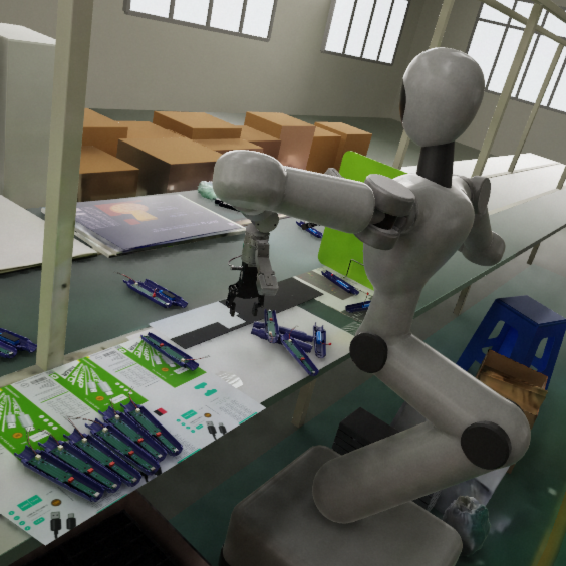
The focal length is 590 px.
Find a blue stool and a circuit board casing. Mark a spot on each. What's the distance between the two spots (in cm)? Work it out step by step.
Blue stool: pixel (520, 315), depth ≈ 297.6 cm
Circuit board casing: pixel (156, 299), depth ≈ 158.5 cm
Offset in the image plane ≈ 145.4 cm
Depth offset = 297.6 − 158.5 = 139.1 cm
Total distance = √(offset in the image plane² + depth offset²) = √(145.4² + 139.1²) = 201.2 cm
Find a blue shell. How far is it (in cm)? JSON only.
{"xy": [150, 420], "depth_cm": 115.2}
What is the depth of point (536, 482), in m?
2.538
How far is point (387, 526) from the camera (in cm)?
171.7
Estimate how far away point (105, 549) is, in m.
1.328
